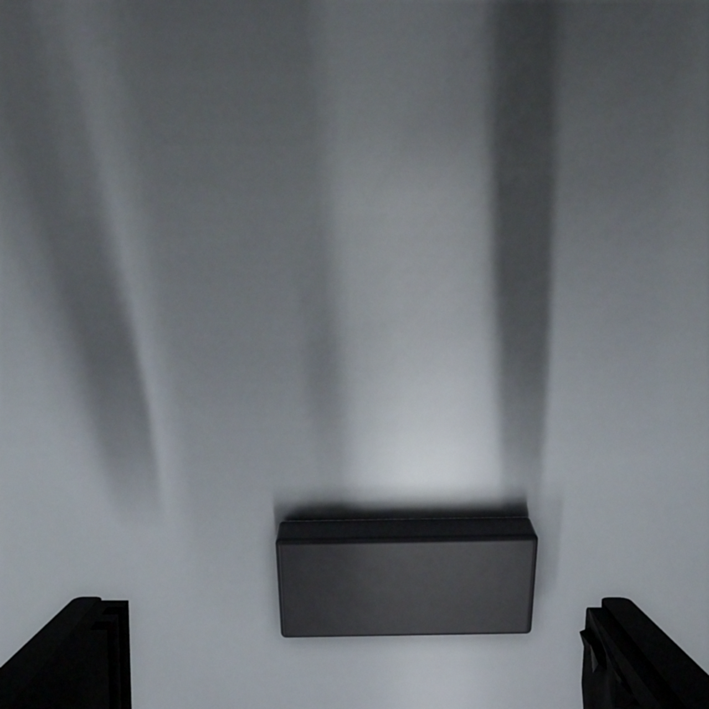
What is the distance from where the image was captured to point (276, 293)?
114 millimetres

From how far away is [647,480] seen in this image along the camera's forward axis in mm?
125

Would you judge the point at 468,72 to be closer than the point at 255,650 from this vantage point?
Yes

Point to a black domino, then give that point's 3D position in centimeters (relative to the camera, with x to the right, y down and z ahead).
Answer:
[414, 579], at (1.0, 3.7, 12.2)

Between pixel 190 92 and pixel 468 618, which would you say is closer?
pixel 190 92

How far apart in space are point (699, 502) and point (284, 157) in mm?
89

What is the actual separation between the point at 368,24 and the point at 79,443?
0.260 ft

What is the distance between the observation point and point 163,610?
0.133 metres

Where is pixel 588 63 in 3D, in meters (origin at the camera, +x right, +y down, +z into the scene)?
(0.033, -0.041, 0.103)

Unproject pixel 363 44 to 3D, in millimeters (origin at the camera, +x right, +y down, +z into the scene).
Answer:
(1, -43, 102)

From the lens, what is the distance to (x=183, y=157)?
0.107m

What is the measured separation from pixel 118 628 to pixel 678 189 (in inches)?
3.83

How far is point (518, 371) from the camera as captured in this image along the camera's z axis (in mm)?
118

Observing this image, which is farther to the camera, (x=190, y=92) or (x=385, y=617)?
(x=385, y=617)

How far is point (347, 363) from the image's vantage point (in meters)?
0.117

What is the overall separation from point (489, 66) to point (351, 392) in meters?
0.053

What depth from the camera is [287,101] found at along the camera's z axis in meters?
0.104

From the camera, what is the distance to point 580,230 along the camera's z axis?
0.111 metres
